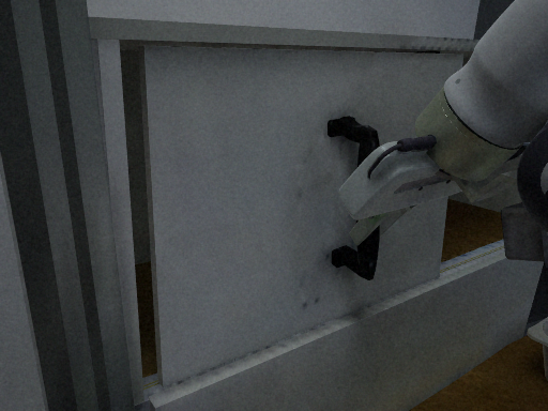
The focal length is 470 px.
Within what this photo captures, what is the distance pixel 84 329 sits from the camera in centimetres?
42.1

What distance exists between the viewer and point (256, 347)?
592 mm

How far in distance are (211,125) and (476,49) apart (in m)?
0.254

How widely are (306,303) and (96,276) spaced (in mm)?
298

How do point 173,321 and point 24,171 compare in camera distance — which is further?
point 173,321

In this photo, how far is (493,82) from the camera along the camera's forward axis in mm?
377

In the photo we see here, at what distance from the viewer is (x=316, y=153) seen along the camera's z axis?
57.3 centimetres

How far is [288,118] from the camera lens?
536 mm

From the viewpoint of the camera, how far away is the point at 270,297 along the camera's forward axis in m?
0.586

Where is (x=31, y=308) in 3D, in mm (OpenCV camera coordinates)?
(-201, 86, 390)

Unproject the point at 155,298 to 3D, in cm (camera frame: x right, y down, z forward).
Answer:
(-12.6, 9.8, 49.9)

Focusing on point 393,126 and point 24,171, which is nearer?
point 24,171

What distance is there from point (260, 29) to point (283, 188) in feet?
0.588

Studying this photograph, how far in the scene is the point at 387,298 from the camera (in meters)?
0.731

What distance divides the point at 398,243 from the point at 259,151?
303mm

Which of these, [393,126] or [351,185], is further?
[393,126]

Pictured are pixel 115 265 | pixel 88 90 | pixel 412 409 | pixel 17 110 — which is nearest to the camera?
pixel 17 110

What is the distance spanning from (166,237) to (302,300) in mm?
223

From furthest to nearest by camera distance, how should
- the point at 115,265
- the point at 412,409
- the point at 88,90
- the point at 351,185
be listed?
the point at 412,409, the point at 351,185, the point at 115,265, the point at 88,90

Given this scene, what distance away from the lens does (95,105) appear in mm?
380

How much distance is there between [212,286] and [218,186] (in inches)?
4.52

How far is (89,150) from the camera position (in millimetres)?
386

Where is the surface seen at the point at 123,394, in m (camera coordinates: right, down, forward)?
(-0.148, 0.185, 0.462)
